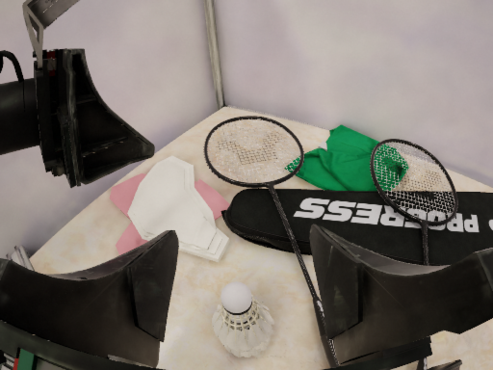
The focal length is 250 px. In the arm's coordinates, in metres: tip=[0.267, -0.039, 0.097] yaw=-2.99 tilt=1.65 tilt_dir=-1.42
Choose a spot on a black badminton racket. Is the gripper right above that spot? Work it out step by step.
Black badminton racket: pixel (451, 218)
Spot straight below the gripper: (251, 294)
Error right in the image ~ 0.353 m
Error up in the image ~ 0.123 m
Image right, in the arm's axes = (cos(yaw), sin(yaw)) = (cos(-2.99), sin(-2.99)) = (-0.989, -0.151)
Image up, in the arm's axes = (-sin(yaw), cos(yaw)) = (0.151, -0.989)
Move = error right * image right + error up * image up = 0.353 * (-0.989, -0.151) + 0.123 * (0.151, -0.989) = (-0.331, -0.175) m
New position = tip + move = (0.267, -0.039) + (-0.331, -0.175) = (-0.064, -0.214) m
Length of the move = sqrt((-0.331)**2 + (-0.175)**2) = 0.374 m
Lined up (within 0.02 m)? 0.374 >= 0.02, so no
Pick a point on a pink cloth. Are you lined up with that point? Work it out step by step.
Pink cloth: pixel (124, 194)
Spot straight below the gripper: (251, 294)
Error right in the image ~ -0.266 m
Error up in the image ~ 0.271 m
Image right, in the arm's axes = (cos(yaw), sin(yaw)) = (cos(-2.99), sin(-2.99)) = (-0.989, -0.151)
Image up, in the arm's axes = (-sin(yaw), cos(yaw)) = (0.151, -0.989)
Move = error right * image right + error up * image up = -0.266 * (-0.989, -0.151) + 0.271 * (0.151, -0.989) = (0.304, -0.228) m
New position = tip + move = (0.267, -0.039) + (0.304, -0.228) = (0.571, -0.267) m
Length of the move = sqrt(0.304**2 + (-0.228)**2) = 0.380 m
Lined up (within 0.02 m)? 0.380 >= 0.02, so no
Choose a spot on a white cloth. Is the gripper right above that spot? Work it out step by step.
White cloth: pixel (157, 198)
Spot straight below the gripper: (251, 294)
Error right in the image ~ -0.176 m
Error up in the image ~ 0.239 m
Image right, in the arm's axes = (cos(yaw), sin(yaw)) = (cos(-2.99), sin(-2.99)) = (-0.989, -0.151)
Image up, in the arm's axes = (-sin(yaw), cos(yaw)) = (0.151, -0.989)
Move = error right * image right + error up * image up = -0.176 * (-0.989, -0.151) + 0.239 * (0.151, -0.989) = (0.210, -0.210) m
New position = tip + move = (0.267, -0.039) + (0.210, -0.210) = (0.477, -0.249) m
Length of the move = sqrt(0.210**2 + (-0.210)**2) = 0.297 m
Lined up (within 0.02 m)? 0.297 >= 0.02, so no
